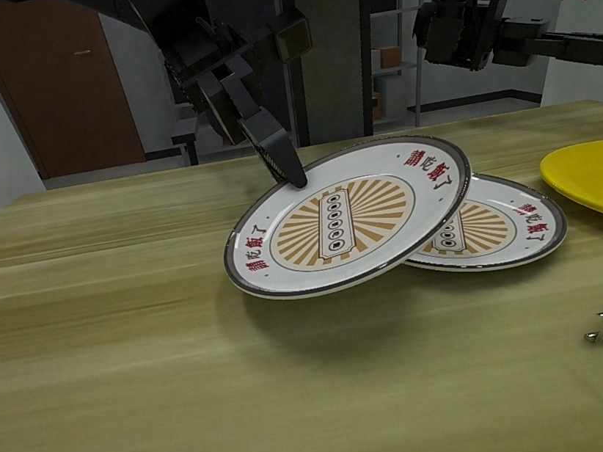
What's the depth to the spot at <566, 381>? about 19.1 centimetres
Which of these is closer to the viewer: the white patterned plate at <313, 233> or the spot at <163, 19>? the white patterned plate at <313, 233>
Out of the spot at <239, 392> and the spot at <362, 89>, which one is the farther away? the spot at <362, 89>
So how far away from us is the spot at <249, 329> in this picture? about 24.5 centimetres
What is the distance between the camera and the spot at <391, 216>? about 23.3 centimetres
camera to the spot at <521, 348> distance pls about 21.1 centimetres
